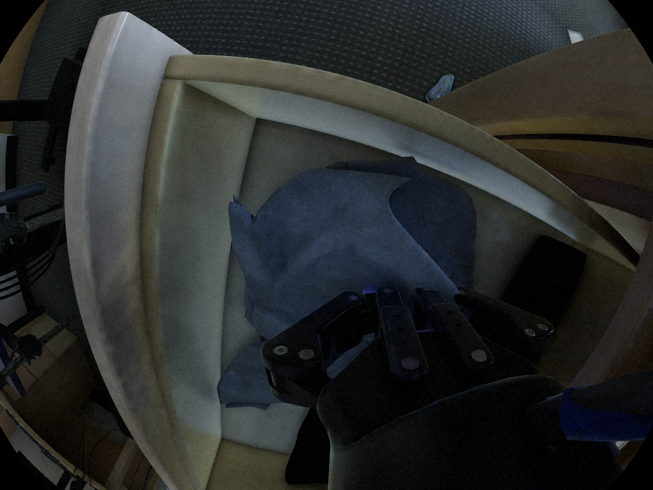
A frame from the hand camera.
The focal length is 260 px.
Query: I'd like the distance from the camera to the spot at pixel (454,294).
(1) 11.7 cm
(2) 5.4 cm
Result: 1
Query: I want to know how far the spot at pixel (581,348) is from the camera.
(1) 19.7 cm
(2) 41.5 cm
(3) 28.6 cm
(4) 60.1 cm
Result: 1
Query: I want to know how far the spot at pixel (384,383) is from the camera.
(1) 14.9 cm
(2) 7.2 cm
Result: 2
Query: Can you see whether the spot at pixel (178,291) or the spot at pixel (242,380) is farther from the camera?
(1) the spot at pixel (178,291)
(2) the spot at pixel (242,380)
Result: 2
